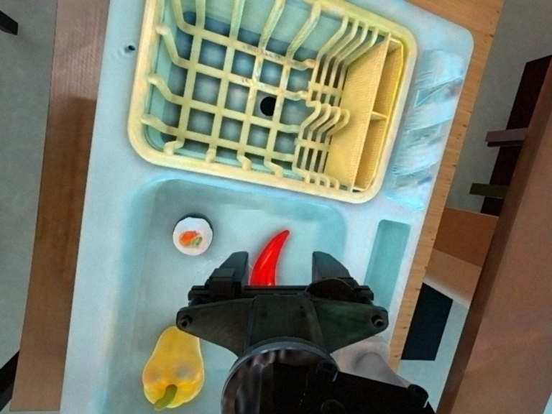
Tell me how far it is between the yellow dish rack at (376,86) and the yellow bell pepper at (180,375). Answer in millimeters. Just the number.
261
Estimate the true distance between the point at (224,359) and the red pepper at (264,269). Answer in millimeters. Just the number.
112
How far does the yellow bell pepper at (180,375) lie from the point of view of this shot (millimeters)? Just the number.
206
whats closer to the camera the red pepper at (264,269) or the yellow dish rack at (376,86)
yellow dish rack
